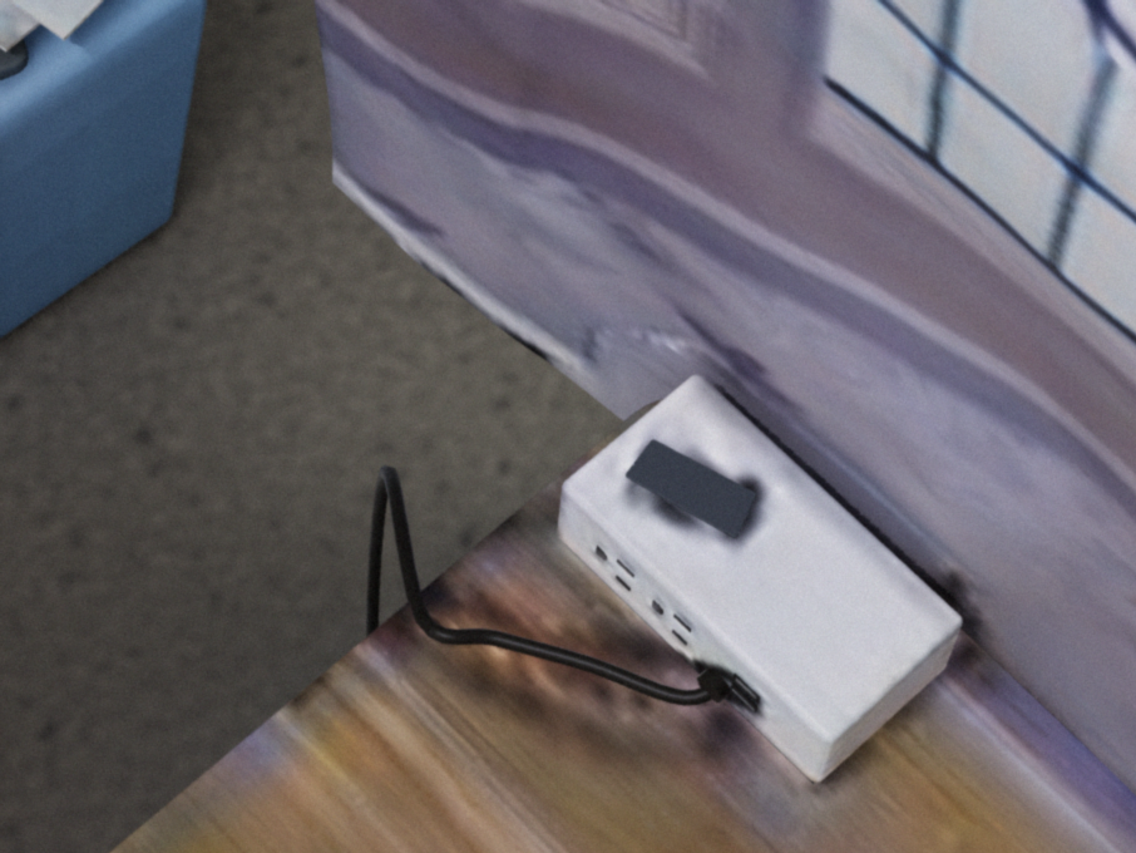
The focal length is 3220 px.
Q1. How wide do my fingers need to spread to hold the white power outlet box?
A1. around 8.1 cm

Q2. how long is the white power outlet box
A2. around 14.3 cm

